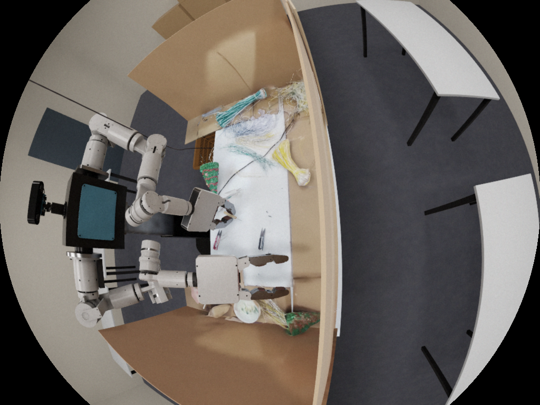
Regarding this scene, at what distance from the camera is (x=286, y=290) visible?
0.567 metres

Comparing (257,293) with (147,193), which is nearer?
(147,193)

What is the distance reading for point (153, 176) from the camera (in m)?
0.515

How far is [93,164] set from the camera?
1.736 feet

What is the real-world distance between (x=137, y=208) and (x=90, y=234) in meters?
0.346

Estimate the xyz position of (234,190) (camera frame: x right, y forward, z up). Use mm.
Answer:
(-158, 828, 53)

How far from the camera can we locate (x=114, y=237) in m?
0.580

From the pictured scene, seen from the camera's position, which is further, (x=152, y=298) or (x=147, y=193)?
(x=152, y=298)

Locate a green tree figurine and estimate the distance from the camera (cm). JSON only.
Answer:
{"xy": [211, 176], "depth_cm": 87.7}

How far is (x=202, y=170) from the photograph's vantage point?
876 millimetres

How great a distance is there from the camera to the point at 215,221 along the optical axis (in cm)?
77.3

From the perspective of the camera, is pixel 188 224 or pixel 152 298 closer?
pixel 188 224

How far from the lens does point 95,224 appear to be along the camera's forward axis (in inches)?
19.90

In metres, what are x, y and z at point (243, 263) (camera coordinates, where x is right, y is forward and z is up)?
(-0.079, 0.542, -0.185)

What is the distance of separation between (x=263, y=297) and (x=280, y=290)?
61mm

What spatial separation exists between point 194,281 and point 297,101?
89.3 cm

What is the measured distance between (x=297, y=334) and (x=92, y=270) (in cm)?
85.8

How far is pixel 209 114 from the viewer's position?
105.1 centimetres
